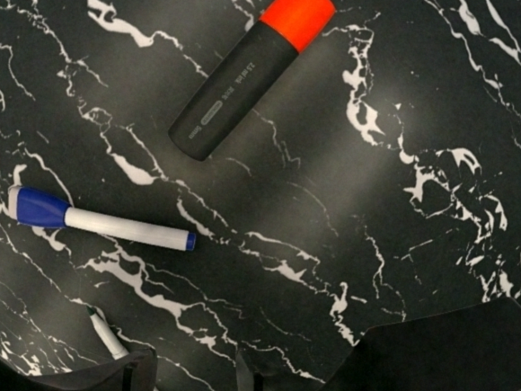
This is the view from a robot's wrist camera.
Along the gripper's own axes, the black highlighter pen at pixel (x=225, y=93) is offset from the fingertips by 1 centimeter to the right, 8 centimeters up and 7 centimeters forward.
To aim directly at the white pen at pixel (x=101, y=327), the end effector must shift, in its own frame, down.
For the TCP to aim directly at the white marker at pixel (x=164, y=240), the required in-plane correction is 2 centimeters to the left and 1 centimeter up.
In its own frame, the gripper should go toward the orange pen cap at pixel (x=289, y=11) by 4 centimeters to the right and 13 centimeters up.
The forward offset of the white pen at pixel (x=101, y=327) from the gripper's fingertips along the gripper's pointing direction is 4 centimeters.
